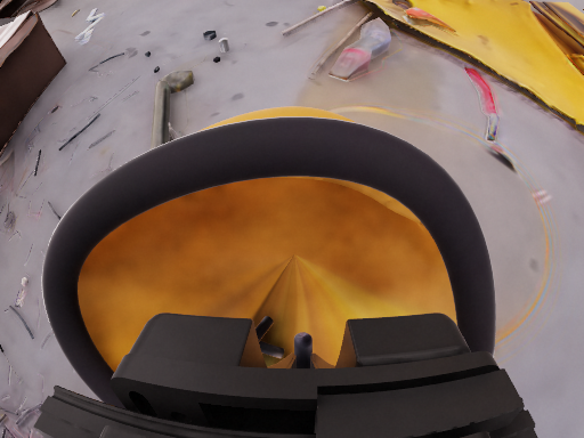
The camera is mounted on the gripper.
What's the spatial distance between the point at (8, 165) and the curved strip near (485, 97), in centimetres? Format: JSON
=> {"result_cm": 68.9}
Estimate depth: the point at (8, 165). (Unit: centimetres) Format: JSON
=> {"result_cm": 29.4}
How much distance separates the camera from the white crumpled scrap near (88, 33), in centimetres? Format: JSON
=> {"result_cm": 40.3}
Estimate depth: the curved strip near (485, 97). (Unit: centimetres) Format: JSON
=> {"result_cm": 30.7}
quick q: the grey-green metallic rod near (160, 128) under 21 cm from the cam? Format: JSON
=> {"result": false}
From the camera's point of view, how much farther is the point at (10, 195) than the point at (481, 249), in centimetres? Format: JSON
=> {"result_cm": 17.9}
